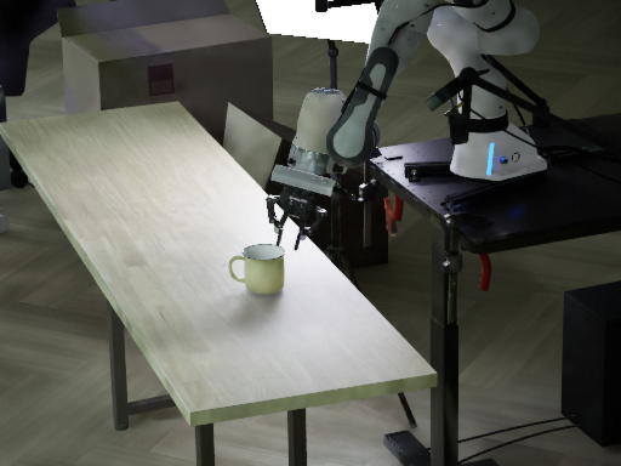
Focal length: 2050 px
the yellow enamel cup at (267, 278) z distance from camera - 4.4 meters
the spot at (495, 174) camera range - 4.7 meters
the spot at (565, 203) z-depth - 4.7 meters
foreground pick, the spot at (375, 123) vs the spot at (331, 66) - the spot at (375, 123)
